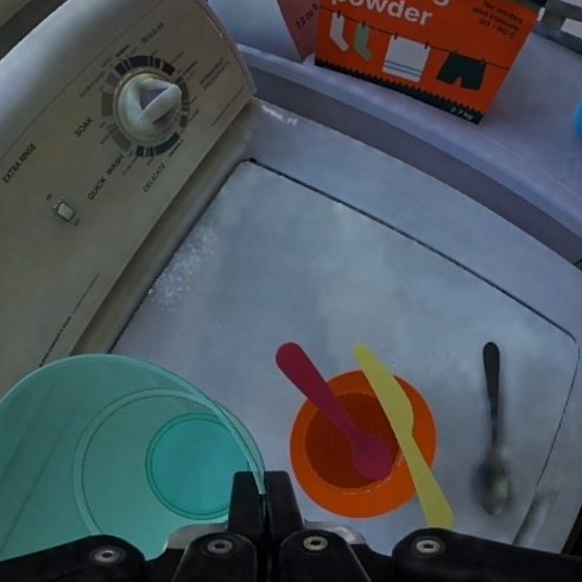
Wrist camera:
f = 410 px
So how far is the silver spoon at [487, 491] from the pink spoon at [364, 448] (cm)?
13.7 centimetres
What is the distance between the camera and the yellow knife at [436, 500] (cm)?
28.0 centimetres
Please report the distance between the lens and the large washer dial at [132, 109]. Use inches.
11.8 inches
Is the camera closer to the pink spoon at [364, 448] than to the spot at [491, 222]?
yep
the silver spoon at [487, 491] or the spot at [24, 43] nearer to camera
the spot at [24, 43]
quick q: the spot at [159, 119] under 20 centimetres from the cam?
nope
